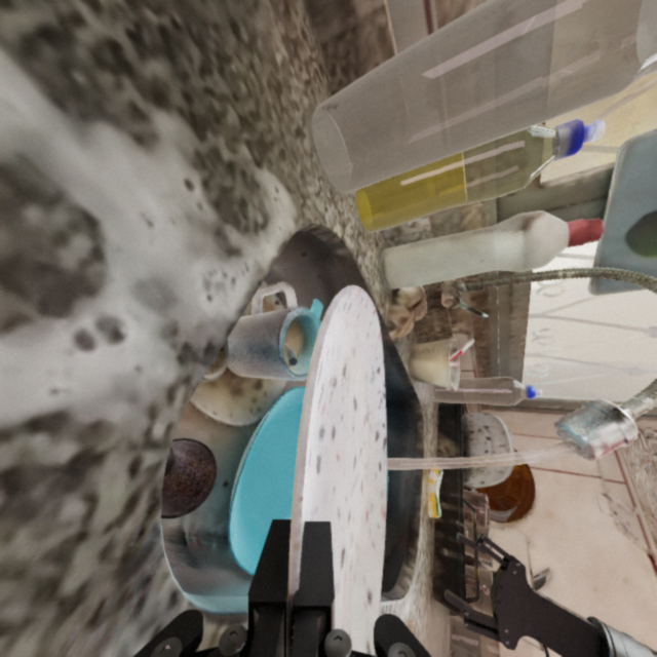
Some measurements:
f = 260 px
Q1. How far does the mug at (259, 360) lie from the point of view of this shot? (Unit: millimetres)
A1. I'd say 274mm.

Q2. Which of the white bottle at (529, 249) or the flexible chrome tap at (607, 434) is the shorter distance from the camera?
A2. It's the flexible chrome tap.

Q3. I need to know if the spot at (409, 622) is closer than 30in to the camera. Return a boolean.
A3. true

